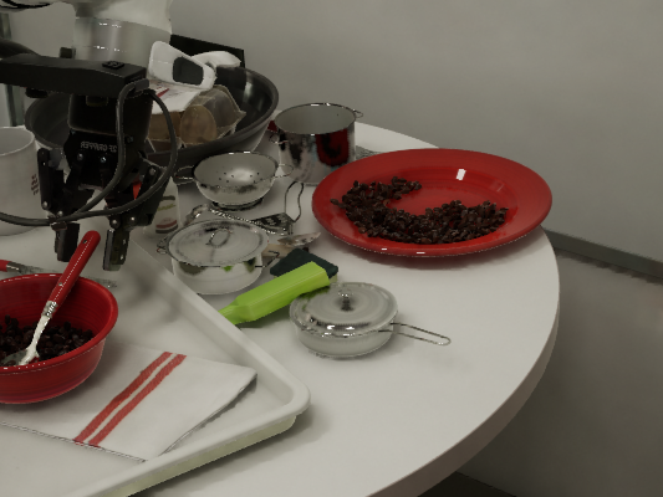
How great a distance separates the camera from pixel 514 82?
5.367ft

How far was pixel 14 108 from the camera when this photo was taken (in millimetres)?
2308

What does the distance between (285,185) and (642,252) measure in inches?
18.30

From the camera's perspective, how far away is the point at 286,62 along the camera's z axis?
1.87m

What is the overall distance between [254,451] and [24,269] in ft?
1.32

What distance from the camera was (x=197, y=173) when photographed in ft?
4.81

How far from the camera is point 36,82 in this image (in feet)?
3.66

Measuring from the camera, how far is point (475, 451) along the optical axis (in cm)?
108.0

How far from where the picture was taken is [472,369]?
1.15 metres

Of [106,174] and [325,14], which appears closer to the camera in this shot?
[106,174]

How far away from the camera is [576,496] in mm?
1870

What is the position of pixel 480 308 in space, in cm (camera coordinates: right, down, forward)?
(14.3, 5.8, 123.8)

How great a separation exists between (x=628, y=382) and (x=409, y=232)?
0.52m

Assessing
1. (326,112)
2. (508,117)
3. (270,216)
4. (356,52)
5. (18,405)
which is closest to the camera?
(18,405)

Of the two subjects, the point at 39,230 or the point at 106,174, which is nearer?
the point at 106,174

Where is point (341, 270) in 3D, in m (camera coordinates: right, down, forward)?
(0.010, 0.022, 1.319)

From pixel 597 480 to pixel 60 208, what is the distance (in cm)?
96.3
